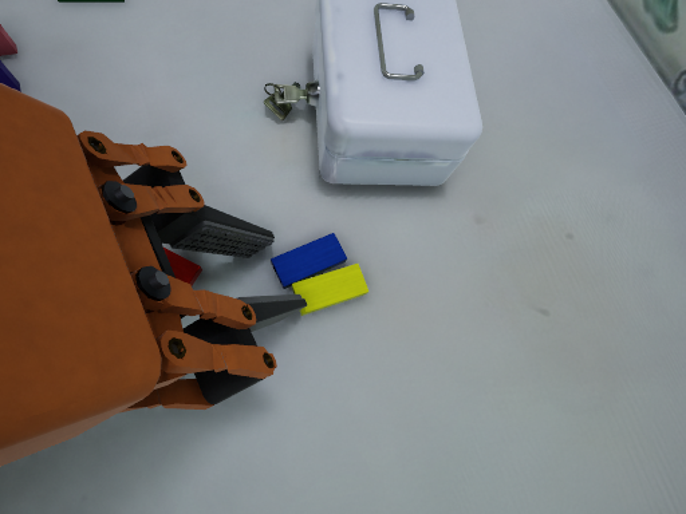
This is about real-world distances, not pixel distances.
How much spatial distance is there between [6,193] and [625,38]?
472 mm

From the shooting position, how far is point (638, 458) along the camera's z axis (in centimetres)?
22.9

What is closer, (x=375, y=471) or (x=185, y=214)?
(x=185, y=214)

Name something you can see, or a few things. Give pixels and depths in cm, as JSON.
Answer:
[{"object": "white lock box", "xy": [424, 102], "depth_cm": 20.8}, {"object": "silver cash box key", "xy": [287, 97], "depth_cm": 24.7}, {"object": "yellow domino", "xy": [314, 295], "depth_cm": 22.0}, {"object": "blue domino", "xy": [298, 268], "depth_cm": 22.3}]

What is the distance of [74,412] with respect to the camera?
0.226ft

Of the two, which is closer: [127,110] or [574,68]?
[127,110]

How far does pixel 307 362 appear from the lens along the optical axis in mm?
215

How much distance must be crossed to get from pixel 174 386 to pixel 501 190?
245 millimetres

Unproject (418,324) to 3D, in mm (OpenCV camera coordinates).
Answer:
(47, 42, 232)

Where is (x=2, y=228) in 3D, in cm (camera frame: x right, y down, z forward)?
(-6.3, -0.5, 7.0)

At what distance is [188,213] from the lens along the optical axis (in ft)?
0.485

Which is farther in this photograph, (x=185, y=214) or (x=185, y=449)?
(x=185, y=449)

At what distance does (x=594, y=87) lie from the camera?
0.324 m

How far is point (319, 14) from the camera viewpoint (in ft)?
0.742

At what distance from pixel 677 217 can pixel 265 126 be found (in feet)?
1.055

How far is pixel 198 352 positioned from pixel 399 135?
0.497 ft

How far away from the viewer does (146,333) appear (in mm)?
87

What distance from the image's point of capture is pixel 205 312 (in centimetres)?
11.9
